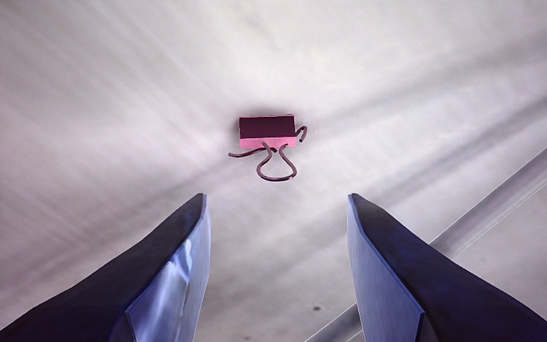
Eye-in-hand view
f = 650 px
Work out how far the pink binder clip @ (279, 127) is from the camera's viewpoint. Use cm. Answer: about 17.4 cm
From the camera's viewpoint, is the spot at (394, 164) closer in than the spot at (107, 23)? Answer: no
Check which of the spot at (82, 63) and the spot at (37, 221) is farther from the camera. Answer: the spot at (37, 221)
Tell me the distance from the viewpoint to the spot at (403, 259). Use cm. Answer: about 12.3 cm
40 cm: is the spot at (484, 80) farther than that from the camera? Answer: no
